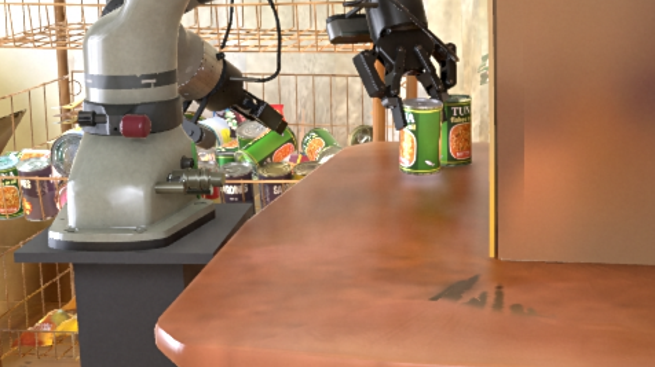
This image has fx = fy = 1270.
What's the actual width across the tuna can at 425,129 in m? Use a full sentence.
Edge to edge, the tuna can at 425,129 spans 0.05 m.

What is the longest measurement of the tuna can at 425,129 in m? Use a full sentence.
The length of the tuna can at 425,129 is about 0.10 m.

